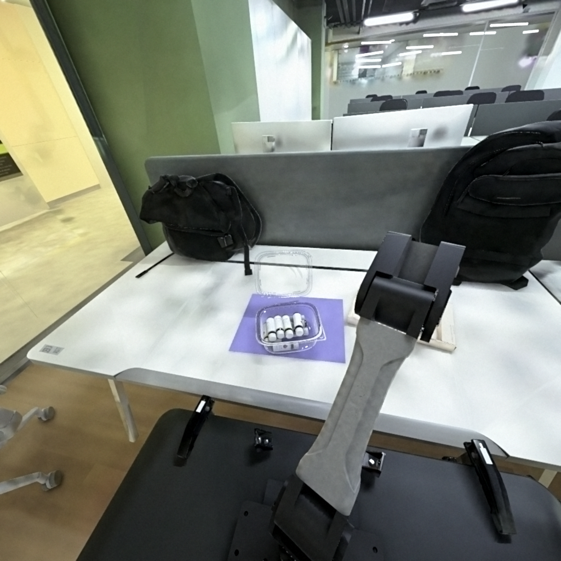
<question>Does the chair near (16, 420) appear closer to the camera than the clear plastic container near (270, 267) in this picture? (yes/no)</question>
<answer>No</answer>
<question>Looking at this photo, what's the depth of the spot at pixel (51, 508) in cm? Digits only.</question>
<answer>103.3</answer>
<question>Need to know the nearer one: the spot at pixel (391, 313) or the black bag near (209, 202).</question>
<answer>spot at pixel (391, 313)</answer>
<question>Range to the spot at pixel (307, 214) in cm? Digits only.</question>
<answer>110.8</answer>
